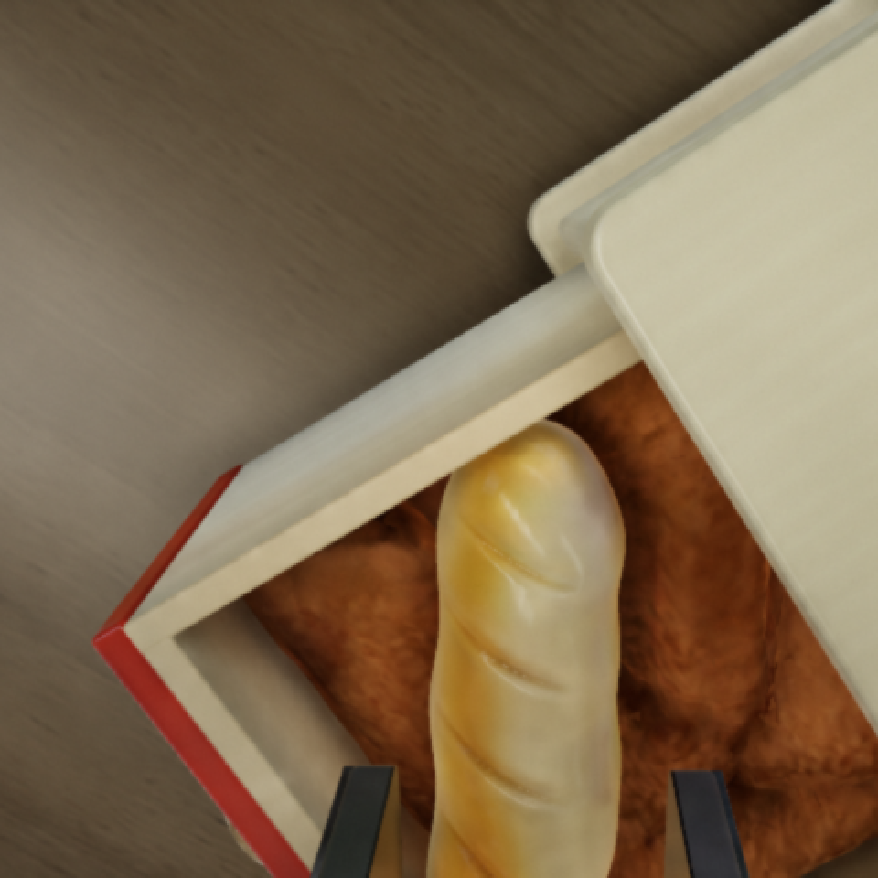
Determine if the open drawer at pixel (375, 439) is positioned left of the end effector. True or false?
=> True
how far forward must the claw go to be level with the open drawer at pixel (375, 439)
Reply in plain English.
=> About 4.5 centimetres along the axis.
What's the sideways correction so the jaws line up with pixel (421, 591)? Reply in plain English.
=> It's 2.0 centimetres to the left.
